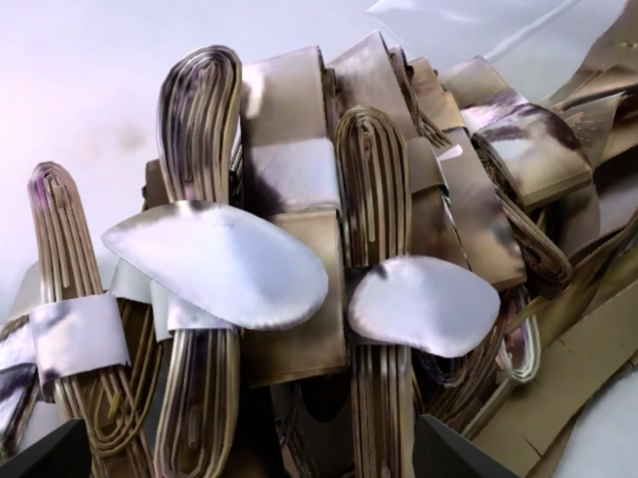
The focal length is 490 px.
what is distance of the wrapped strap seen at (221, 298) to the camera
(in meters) Depth: 0.181 meters.
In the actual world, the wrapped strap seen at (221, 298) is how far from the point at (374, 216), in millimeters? About 93 millimeters.
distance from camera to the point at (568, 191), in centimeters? Roughly 33.7 centimeters from the viewpoint.
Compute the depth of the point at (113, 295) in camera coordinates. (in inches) It's roughly 9.1 inches from the lens.
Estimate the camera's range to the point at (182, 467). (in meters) Depth: 0.168 meters.
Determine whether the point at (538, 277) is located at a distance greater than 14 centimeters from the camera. Yes
